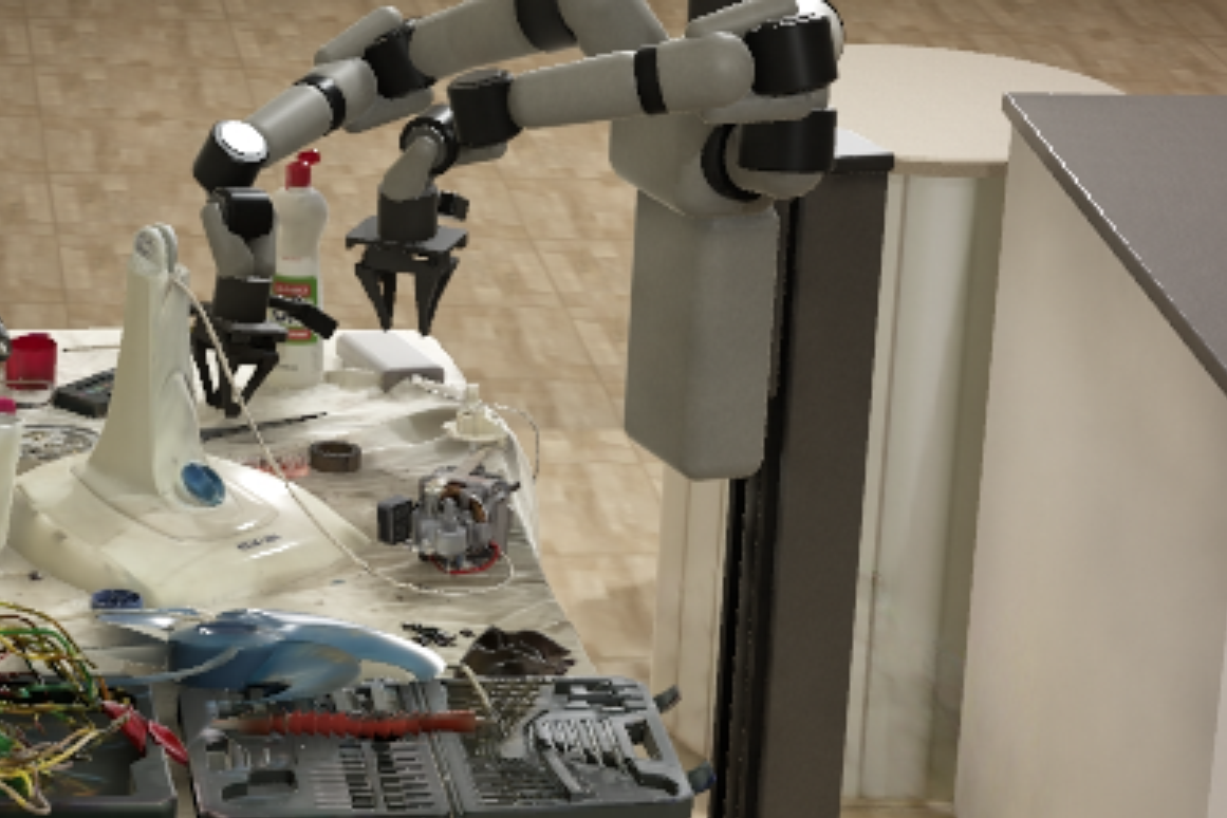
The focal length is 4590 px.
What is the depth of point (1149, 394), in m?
5.164
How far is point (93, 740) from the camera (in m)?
3.876
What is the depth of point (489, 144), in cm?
424.6
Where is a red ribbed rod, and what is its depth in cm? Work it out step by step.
Position in the image: (413, 727)
Endpoints: (212, 724), (496, 724)
Span in the image = 496 - 212 = 284 px
Actual span: about 24.0 cm
Distance = focal length * actual span / span in the image = 4590 * 24.0 / 284 = 387.9 cm
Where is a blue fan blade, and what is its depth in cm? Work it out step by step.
Position in the image: (229, 654)
Endpoints: (95, 656), (437, 656)
Span in the image = 437 - 95 = 342 px
Actual span: about 29.8 cm
Distance = focal length * actual span / span in the image = 4590 * 29.8 / 342 = 399.9 cm
